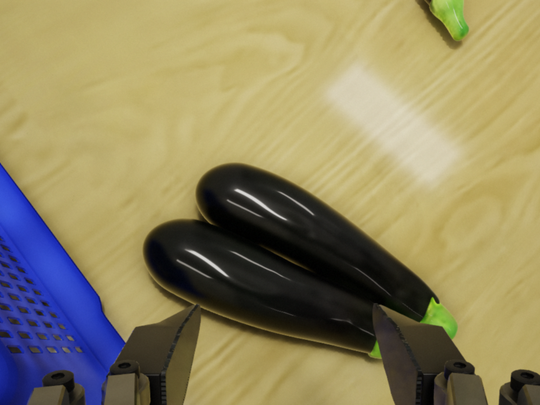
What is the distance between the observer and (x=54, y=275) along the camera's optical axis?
0.30m

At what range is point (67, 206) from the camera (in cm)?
32.4

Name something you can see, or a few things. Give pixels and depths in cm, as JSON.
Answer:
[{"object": "dark purple eggplant", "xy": [249, 293], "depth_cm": 28.4}]

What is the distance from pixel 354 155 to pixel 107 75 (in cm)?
16.4

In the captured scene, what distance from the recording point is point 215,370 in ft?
1.00

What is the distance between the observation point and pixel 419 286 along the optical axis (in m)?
0.31

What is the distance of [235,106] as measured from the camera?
1.212ft

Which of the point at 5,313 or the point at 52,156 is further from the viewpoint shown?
the point at 52,156

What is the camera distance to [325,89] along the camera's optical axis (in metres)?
0.39

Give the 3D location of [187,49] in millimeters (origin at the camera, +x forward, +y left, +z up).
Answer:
(380, 55, 101)

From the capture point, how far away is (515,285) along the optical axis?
0.35 meters

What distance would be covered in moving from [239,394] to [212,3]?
0.851 feet

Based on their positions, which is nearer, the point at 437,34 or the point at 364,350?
the point at 364,350

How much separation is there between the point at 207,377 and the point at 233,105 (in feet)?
0.55

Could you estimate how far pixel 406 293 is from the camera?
1.019 ft

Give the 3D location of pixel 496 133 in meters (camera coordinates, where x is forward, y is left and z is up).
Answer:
(0.398, -0.158, 0.048)

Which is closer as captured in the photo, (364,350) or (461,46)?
(364,350)

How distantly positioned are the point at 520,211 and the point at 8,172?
31.8 centimetres
